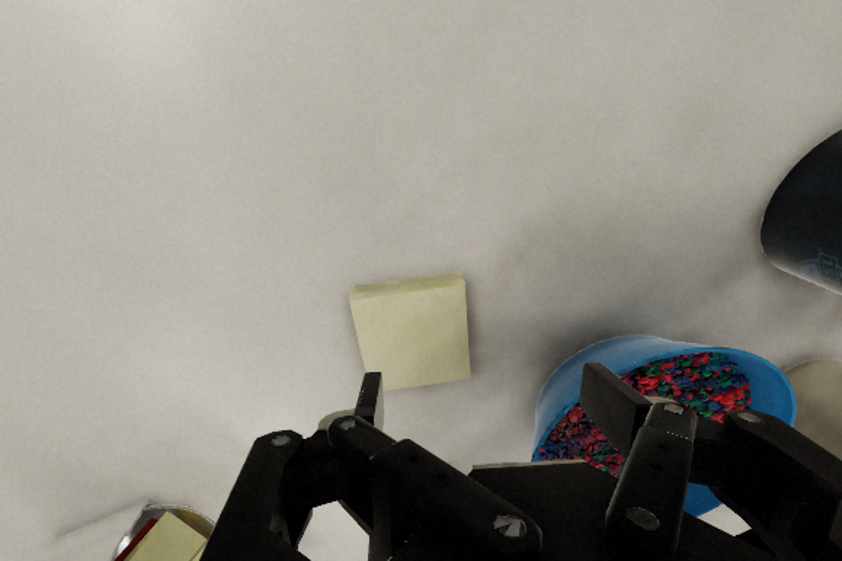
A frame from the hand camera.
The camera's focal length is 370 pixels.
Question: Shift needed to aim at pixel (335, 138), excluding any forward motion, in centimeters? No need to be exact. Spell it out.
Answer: Left: seven centimetres and up: eleven centimetres

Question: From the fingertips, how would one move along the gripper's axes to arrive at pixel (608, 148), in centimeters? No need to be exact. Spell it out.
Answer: Right: nine centimetres, up: eleven centimetres and forward: eight centimetres

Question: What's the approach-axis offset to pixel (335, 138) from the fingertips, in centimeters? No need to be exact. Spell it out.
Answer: Seven centimetres

